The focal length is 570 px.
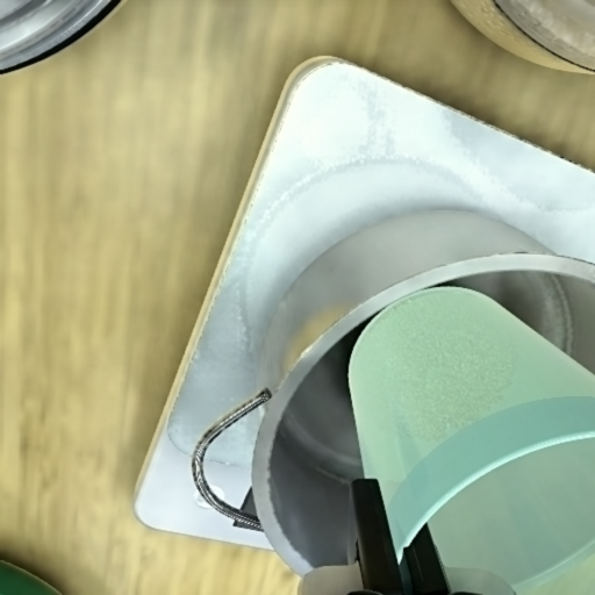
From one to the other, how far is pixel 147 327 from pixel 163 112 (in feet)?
0.26

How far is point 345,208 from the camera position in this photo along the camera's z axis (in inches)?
7.04

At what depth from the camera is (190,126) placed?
0.19 m

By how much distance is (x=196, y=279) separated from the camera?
21.2 cm

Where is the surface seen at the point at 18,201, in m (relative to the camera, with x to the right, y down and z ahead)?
(-0.094, -0.032, 0.192)

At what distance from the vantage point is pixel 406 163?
175mm

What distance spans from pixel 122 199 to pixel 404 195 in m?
0.10

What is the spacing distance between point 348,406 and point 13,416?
132mm

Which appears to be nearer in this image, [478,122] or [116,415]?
[478,122]

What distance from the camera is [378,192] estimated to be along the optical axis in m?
0.18

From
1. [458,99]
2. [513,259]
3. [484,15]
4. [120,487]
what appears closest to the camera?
[513,259]

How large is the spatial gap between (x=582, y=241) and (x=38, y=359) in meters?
0.20

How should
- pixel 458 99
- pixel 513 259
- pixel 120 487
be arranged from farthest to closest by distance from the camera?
pixel 120 487 → pixel 458 99 → pixel 513 259

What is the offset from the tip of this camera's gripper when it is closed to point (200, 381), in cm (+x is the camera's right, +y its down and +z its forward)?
(-5.3, -2.4, 6.0)

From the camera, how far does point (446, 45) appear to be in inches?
7.41

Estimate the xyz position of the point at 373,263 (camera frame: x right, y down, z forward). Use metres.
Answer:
(0.020, -0.009, 0.151)

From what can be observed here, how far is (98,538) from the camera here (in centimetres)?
26.0

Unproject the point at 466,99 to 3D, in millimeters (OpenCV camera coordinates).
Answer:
(58, -68, 197)

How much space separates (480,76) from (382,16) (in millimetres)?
39

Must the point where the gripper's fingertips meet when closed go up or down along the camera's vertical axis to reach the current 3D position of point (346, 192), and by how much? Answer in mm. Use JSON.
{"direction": "up", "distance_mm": 86}

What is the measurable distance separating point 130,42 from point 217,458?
0.14m

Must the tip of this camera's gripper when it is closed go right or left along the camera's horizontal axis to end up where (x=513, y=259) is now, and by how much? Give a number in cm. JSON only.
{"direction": "right", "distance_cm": 2.9}

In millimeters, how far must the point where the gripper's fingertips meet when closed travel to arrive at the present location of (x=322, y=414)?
73

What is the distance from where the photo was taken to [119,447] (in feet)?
0.79

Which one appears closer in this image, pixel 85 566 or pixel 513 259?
pixel 513 259

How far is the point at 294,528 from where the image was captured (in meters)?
0.17

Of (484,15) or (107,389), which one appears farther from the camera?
(107,389)
